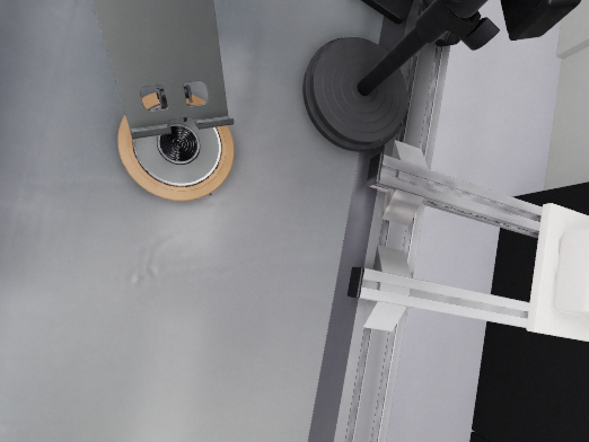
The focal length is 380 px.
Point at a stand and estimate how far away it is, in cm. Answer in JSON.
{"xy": [187, 147], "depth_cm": 32.4}
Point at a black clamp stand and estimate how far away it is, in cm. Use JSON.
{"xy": [335, 100], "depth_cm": 36.1}
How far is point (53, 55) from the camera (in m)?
0.30
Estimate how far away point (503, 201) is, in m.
0.43
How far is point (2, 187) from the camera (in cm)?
28.9
